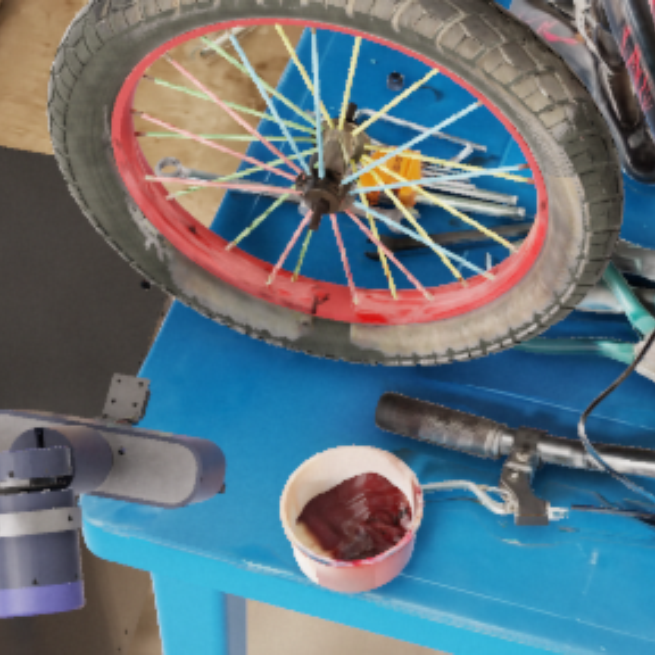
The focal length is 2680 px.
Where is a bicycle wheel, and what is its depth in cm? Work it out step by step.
Position in the image: (533, 303)
Edges: (66, 183), (622, 183)
Span in pixels = 622 − 66 = 556 px
True span ≈ 43.1 cm
Distance = focal length × true span ÷ span in pixels = 2680 × 43.1 ÷ 556 = 207.7 cm
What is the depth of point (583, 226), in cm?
195.5
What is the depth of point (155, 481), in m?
1.827
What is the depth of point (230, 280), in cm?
211.4
